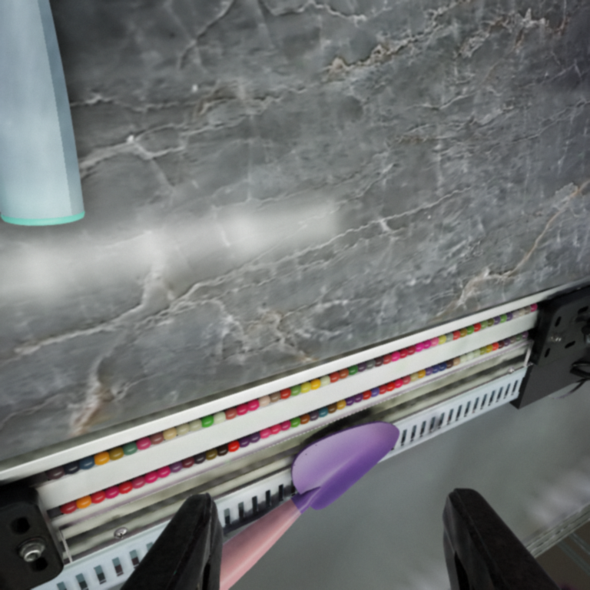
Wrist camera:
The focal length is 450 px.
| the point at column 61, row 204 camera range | 6 inches |
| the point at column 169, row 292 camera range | 9 inches |
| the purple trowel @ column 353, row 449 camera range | 14 inches |
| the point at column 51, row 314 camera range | 8 inches |
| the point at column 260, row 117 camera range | 8 inches |
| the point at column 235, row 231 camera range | 9 inches |
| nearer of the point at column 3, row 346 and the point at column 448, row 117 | The point at column 3, row 346 |
